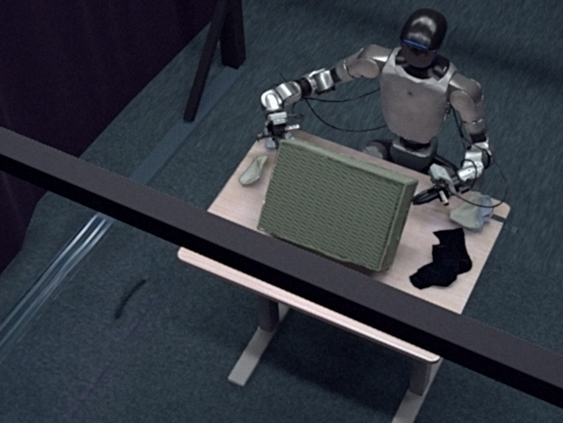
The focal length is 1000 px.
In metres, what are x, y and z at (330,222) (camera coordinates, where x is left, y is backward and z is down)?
(-0.133, -2.738, 0.029)

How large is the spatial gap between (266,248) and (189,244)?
4.05 inches

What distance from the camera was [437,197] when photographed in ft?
8.99

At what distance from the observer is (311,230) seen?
2761 millimetres

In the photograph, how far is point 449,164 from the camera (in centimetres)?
311.8

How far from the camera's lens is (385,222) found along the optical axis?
2682 millimetres

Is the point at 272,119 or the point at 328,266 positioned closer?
the point at 328,266

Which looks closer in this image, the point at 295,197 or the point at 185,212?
the point at 185,212

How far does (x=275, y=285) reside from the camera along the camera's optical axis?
120.2 centimetres

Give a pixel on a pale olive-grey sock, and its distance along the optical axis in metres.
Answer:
(465,219), 2.893 metres

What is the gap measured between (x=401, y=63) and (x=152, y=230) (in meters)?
1.71

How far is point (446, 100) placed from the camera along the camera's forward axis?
9.220ft

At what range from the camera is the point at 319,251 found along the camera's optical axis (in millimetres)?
2757

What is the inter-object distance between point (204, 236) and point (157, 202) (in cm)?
8.2

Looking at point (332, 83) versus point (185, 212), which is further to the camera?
point (332, 83)

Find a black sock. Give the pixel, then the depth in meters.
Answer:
(434,269), 2.784 meters

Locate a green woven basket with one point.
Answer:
(335,186)

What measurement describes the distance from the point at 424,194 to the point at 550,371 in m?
1.68

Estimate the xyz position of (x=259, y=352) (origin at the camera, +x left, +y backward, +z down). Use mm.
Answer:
(75, -3466, 486)

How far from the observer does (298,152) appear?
9.045 ft
